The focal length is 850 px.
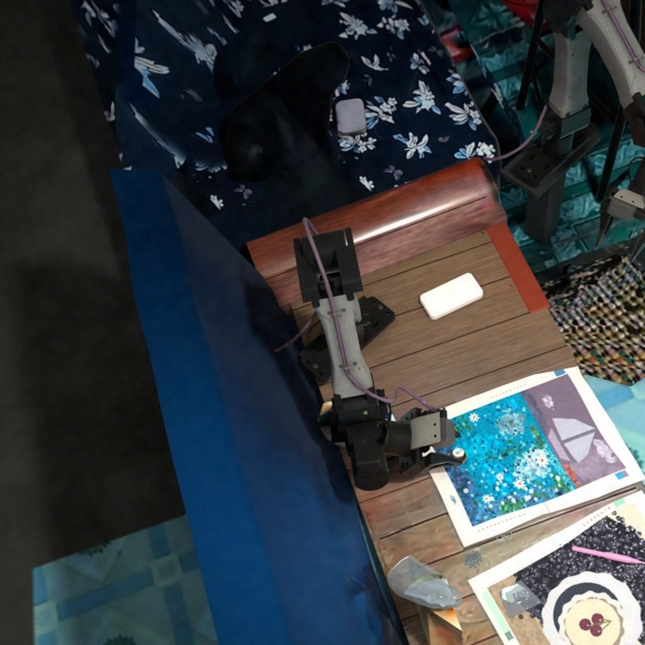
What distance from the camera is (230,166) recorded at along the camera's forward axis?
188.4cm

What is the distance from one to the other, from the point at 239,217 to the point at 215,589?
0.99 meters

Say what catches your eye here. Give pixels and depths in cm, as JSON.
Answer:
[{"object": "small rounded case", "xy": [352, 109], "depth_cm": 191.8}, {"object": "white power bank", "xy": [465, 288], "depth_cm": 168.2}, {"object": "black bag", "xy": [259, 121], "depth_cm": 183.1}, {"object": "clear plastic bag", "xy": [411, 584], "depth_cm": 125.1}]

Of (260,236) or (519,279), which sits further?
(260,236)

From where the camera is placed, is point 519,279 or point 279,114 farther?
point 279,114

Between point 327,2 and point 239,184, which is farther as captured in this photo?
point 327,2

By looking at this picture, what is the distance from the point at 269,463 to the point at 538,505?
0.52m

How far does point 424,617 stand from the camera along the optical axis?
1327 millimetres

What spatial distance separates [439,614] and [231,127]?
111.0 centimetres

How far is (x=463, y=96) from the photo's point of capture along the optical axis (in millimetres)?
1925

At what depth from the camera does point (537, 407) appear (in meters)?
1.55

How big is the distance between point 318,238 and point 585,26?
600mm

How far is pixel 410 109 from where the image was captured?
75.25 inches

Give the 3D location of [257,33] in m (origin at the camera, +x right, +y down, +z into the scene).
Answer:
(-0.161, -0.722, 2.111)

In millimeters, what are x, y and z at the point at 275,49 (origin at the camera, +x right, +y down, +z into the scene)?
(-115, -668, 2070)

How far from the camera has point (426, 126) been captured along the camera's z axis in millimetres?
1883

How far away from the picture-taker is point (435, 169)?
1.83 meters

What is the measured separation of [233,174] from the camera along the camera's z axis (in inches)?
74.17
